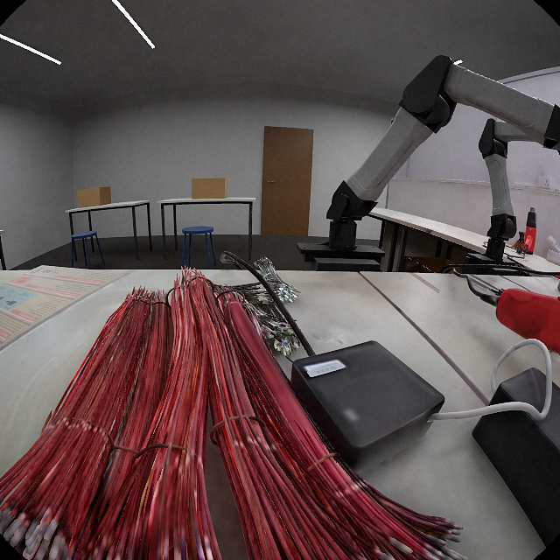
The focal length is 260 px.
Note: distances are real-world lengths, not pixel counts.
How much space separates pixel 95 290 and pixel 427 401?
1.399 ft

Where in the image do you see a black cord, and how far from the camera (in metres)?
(283, 310), 0.235 metres

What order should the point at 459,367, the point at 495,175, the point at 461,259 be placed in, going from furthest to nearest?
1. the point at 461,259
2. the point at 495,175
3. the point at 459,367

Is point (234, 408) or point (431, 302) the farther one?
point (431, 302)

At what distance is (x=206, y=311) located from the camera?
19.8 cm

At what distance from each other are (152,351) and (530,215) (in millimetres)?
1587

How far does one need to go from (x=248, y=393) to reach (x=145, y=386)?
3.13 inches

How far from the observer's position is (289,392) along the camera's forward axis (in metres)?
0.145

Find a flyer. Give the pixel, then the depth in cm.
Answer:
(47,290), 31.1 cm

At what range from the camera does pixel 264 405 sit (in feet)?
0.466

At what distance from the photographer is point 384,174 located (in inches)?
17.11

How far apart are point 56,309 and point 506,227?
101.9cm

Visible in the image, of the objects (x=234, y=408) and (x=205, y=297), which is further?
(x=205, y=297)

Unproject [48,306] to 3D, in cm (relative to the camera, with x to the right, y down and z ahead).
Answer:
(-32.7, 3.8, 26.4)

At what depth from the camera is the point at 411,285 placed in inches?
16.07

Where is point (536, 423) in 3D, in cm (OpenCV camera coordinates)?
(14.1, 7.9, 7.6)

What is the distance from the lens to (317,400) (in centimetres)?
13.3

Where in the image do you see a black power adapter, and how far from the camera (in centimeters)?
(387, 408), 12.4 centimeters

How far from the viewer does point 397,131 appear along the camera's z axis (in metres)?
0.379

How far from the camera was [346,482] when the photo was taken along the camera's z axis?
0.290ft
